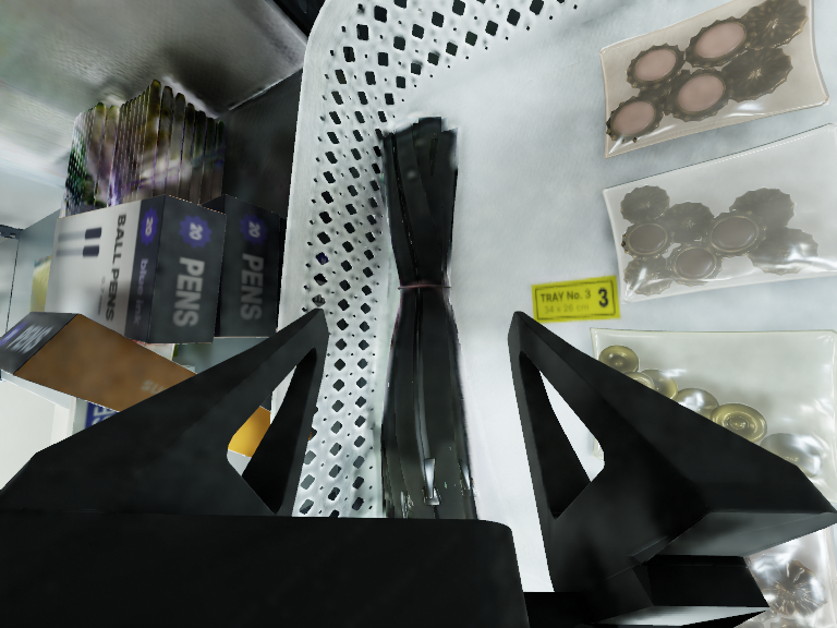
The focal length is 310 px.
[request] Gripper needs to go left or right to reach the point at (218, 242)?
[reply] I'd say left.
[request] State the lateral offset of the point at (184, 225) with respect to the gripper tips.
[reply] For the point at (184, 225): 10.9 cm to the left.
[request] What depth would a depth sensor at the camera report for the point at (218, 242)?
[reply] 15.7 cm or so.
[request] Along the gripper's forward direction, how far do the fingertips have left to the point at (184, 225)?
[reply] About 4.8 cm, forward only.
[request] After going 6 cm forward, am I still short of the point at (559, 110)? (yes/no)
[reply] Yes
